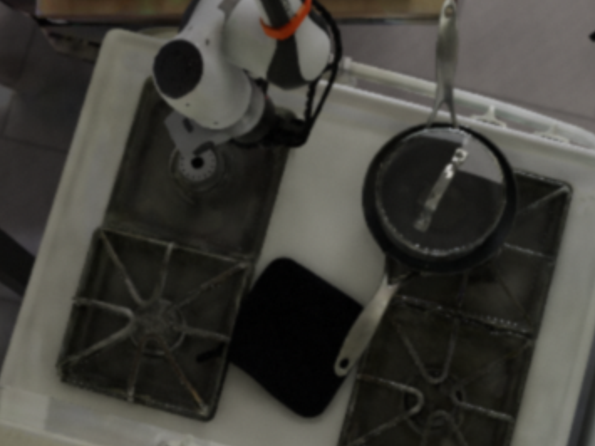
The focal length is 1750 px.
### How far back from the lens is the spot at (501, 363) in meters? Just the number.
2.33

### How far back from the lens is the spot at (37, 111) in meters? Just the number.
3.39

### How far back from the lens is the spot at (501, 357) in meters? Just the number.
2.33

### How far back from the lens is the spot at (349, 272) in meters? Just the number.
2.40

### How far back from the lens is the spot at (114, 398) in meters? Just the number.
2.38

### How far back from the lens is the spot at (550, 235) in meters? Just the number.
2.40

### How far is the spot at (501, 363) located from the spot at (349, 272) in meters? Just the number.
0.24

